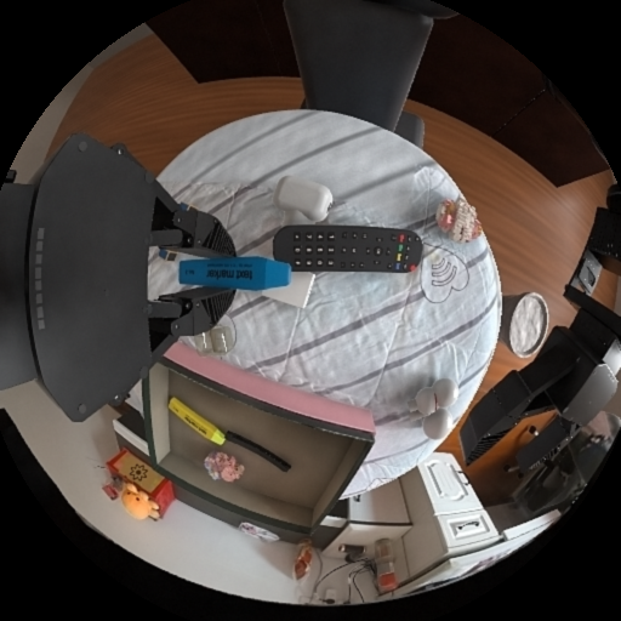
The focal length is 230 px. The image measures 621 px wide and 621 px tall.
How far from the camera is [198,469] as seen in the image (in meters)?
0.301

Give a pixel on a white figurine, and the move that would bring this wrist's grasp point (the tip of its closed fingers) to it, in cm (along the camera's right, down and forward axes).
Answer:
(429, 400), offset (20.7, 13.3, 4.4)

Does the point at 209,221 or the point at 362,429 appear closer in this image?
the point at 209,221

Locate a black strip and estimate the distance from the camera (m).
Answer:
(239, 442), 0.272 m

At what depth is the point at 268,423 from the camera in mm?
274

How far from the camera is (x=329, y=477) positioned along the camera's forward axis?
0.279 m

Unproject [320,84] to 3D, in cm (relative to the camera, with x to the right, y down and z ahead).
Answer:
(1.6, -35.7, 23.6)

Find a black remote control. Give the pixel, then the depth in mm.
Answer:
[405,246], 207 mm

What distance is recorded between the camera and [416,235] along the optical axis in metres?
0.201

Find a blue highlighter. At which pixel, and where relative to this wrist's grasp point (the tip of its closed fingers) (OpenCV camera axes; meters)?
(222, 275), offset (0.004, 0.004, -0.010)

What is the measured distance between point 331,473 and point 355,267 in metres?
0.289

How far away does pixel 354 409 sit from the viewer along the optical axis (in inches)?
9.93

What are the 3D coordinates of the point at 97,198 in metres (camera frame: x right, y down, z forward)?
(-0.060, -0.032, 0.039)

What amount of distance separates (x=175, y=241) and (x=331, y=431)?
0.675 feet

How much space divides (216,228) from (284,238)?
7.6 centimetres

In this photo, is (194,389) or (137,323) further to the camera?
(194,389)

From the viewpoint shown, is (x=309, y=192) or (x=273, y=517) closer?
(x=309, y=192)

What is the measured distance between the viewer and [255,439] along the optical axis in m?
0.281

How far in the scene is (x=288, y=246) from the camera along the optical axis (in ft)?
0.673

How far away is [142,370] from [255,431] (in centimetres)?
25.6

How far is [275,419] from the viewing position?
272 millimetres
